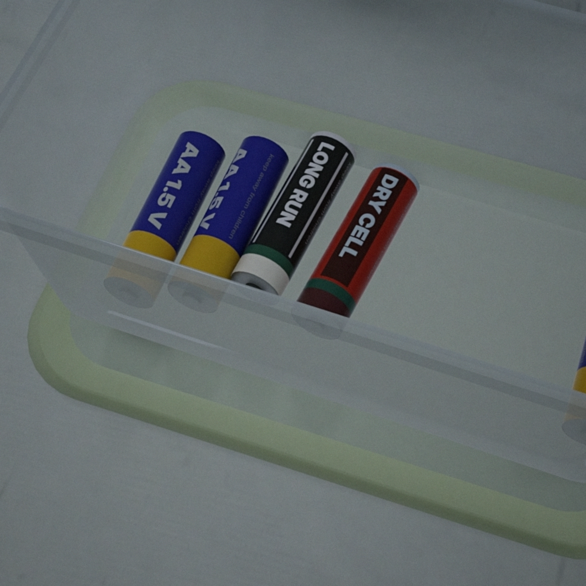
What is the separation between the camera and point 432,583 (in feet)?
0.88

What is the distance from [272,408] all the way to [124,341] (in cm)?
4.3

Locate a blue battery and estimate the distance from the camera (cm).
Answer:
[163, 217], 29.6 cm

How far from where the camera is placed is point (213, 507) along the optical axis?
27.8cm

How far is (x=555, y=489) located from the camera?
278mm

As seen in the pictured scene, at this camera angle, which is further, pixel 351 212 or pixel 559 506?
pixel 351 212

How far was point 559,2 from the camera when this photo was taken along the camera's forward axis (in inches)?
14.09

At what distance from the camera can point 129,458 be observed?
0.932ft

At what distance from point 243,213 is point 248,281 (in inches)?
0.75

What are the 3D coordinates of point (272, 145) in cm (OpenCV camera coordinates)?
(-0.6, -3.9, 30.8)

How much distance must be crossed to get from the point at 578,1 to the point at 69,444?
0.677ft

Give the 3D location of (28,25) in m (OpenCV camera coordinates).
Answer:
(-0.081, -0.082, 0.353)

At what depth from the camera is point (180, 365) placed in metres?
0.29

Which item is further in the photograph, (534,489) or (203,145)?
(203,145)

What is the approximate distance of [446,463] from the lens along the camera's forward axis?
28.1 cm

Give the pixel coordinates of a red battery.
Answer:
(330, 290)

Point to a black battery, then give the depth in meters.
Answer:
[291, 216], 0.297 meters

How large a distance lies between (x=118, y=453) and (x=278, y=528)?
44 mm

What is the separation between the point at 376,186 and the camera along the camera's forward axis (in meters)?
0.30
